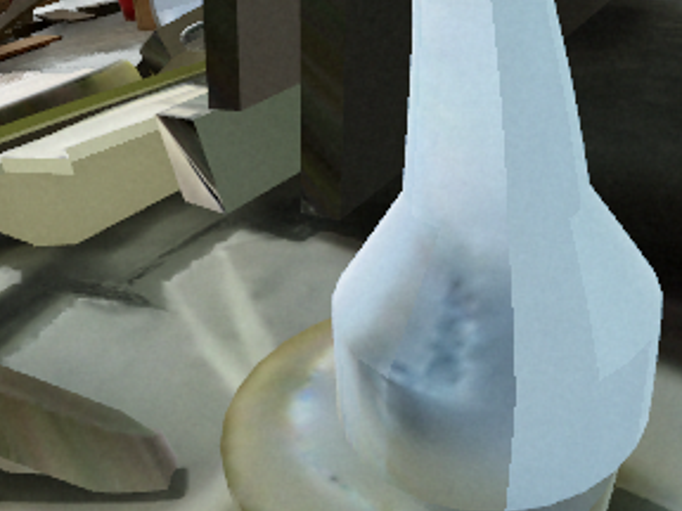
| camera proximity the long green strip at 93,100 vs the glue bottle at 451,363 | the glue bottle |
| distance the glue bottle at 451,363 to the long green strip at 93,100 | 210 mm |
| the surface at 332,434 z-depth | 76 mm |
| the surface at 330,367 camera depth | 87 mm |
